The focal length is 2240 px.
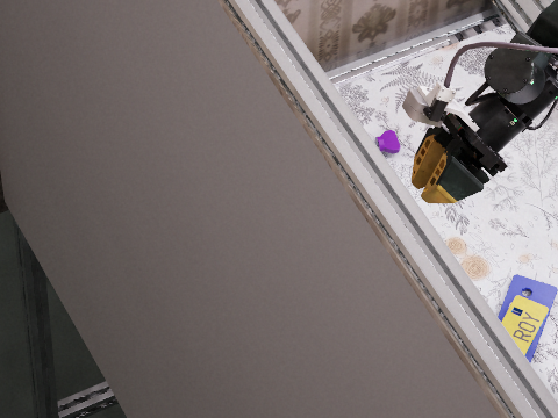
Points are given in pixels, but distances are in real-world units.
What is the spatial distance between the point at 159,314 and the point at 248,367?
0.265 meters

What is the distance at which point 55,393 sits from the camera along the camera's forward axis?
130.84 inches

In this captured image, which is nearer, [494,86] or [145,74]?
[145,74]

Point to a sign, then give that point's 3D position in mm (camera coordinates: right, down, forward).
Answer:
(524, 283), at (310, 95, 2830)

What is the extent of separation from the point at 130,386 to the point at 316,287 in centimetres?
83.3

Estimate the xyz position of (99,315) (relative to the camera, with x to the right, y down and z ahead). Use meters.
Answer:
(-0.216, 0.128, 2.689)

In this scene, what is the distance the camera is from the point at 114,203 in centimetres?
240.8

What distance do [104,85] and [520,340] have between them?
748 mm

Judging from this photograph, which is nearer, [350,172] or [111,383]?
[350,172]

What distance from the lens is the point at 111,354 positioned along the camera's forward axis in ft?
8.905

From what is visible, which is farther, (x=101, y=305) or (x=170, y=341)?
(x=101, y=305)

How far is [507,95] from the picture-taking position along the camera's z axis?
2.514 meters

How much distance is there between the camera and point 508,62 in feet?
8.232

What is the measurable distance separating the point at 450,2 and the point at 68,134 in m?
0.826

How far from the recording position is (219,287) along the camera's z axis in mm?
2153

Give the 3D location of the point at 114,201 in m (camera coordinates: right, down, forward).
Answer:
(-0.177, -0.008, 2.404)

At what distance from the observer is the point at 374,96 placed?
3020 millimetres

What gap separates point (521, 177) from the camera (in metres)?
2.943
